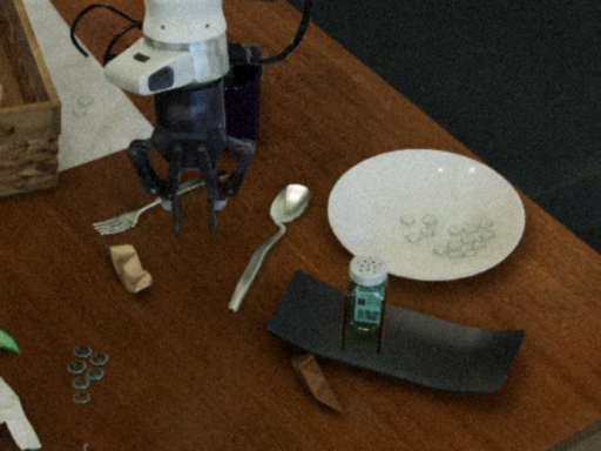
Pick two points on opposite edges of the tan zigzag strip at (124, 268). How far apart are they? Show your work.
Physical span ≈ 2.7 cm
Edge pixels: (117, 273), (138, 260)
Apparent span = √((138 - 117)² + (273 - 260)²) = 25 px
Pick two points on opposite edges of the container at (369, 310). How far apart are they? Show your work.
Physical span ≈ 4.4 cm
Edge pixels: (344, 311), (386, 315)
Apparent span = √((386 - 344)² + (315 - 311)²) = 42 px
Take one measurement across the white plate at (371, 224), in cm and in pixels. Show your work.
Physical span ≈ 21.9 cm
Edge pixels: (327, 214), (524, 214)
Apparent span = 524 - 327 = 197 px
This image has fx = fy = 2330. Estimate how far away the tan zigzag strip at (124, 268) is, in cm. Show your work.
Depth = focal length · physical span / apparent span = 2330 · 2.7 / 25 = 251.6 cm
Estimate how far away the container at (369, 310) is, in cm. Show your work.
Depth = focal length · physical span / apparent span = 2330 · 4.4 / 42 = 244.1 cm
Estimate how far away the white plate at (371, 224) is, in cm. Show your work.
Depth = focal length · physical span / apparent span = 2330 · 21.9 / 197 = 259.0 cm
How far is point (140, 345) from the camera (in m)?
2.455
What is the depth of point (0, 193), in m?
2.618
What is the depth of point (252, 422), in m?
2.376
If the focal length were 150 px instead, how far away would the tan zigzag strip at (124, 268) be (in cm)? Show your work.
Depth = focal length · physical span / apparent span = 150 · 2.7 / 25 = 16.2 cm
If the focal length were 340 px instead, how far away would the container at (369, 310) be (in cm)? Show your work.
Depth = focal length · physical span / apparent span = 340 · 4.4 / 42 = 35.6 cm
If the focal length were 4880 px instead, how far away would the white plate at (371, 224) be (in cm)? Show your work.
Depth = focal length · physical span / apparent span = 4880 · 21.9 / 197 = 542.5 cm
